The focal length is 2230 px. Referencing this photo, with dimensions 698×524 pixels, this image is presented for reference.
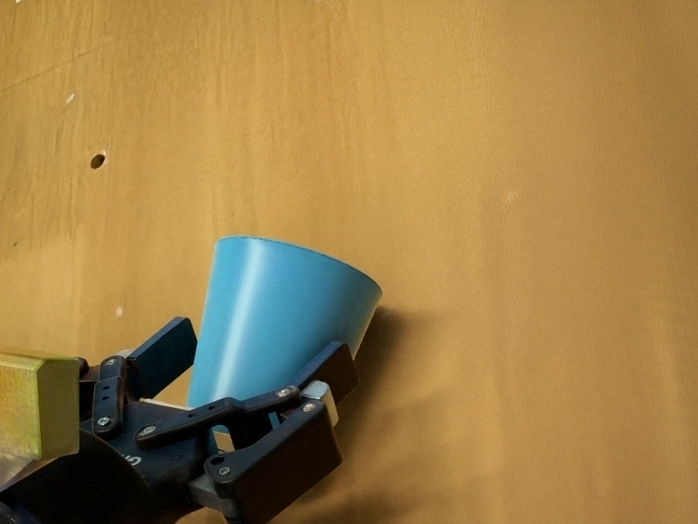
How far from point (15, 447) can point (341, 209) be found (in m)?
0.29

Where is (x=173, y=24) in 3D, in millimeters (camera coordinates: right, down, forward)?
(-93, -126, 1188)

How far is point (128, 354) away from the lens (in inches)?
38.88

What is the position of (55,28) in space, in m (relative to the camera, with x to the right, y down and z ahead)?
(-0.164, -0.130, 1.243)

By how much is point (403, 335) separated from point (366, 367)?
0.02 meters

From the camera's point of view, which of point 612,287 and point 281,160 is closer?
point 612,287

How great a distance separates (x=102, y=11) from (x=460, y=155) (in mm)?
287

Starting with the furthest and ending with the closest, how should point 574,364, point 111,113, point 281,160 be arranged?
point 111,113 → point 281,160 → point 574,364

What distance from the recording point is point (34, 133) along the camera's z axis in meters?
1.21

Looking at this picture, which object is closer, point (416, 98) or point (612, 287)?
point (612, 287)

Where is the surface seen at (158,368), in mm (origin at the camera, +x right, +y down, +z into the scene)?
(-84, 47, 987)

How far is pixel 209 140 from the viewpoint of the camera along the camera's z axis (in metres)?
1.13

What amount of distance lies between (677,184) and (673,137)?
2.5 cm

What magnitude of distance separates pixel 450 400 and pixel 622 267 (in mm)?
93

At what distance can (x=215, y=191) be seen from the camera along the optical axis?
1105 mm

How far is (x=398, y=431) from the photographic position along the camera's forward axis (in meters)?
0.97

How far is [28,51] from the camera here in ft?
4.08

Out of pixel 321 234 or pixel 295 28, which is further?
pixel 295 28

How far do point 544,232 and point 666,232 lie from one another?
6.0 cm

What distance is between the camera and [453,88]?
105.3 cm

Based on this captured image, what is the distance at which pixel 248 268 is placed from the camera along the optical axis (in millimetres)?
958

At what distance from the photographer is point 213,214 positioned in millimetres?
1098

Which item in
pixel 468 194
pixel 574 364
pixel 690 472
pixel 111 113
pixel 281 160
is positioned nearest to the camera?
pixel 690 472
